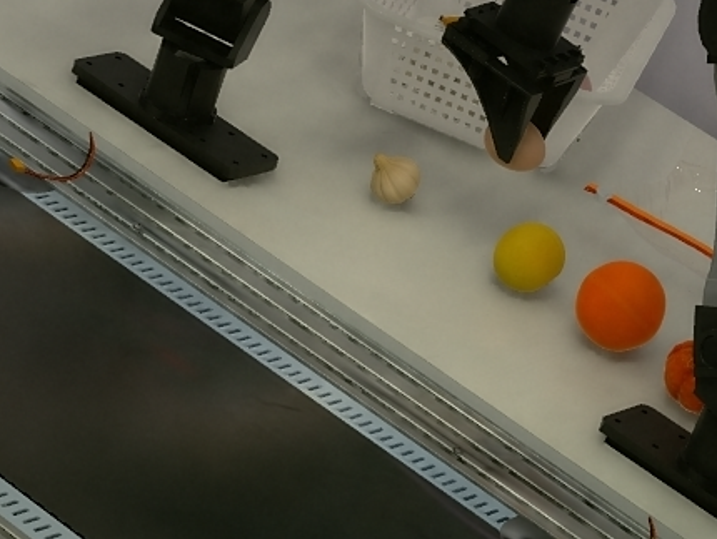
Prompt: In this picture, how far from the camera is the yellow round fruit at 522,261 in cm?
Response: Approx. 347 centimetres.

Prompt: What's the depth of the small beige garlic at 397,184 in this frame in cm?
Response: Approx. 355 centimetres.

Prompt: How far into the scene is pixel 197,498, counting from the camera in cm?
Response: Approx. 300 centimetres.

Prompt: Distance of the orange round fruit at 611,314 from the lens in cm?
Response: Approx. 342 centimetres.

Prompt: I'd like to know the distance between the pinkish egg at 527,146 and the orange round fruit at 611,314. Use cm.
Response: Approx. 18 centimetres.

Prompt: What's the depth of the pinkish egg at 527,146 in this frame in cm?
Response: Approx. 350 centimetres.

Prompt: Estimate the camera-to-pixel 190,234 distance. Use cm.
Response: Approx. 339 centimetres.

